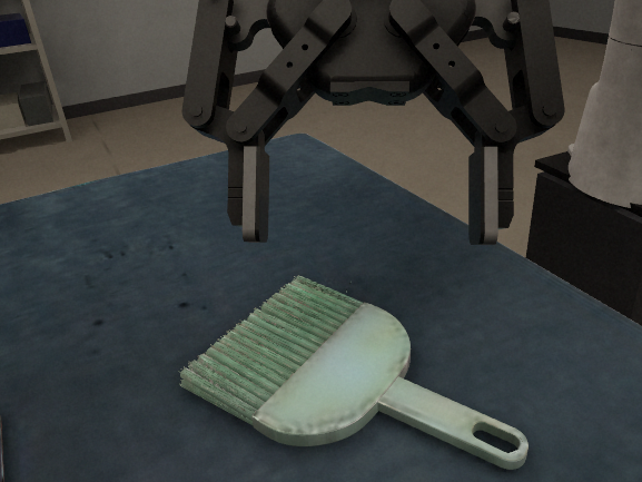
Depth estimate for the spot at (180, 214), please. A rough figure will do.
approx. 55cm
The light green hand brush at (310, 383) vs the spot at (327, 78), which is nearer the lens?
the spot at (327, 78)
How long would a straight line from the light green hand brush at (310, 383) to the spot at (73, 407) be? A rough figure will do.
approx. 15cm
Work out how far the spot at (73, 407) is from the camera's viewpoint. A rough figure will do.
approx. 33cm
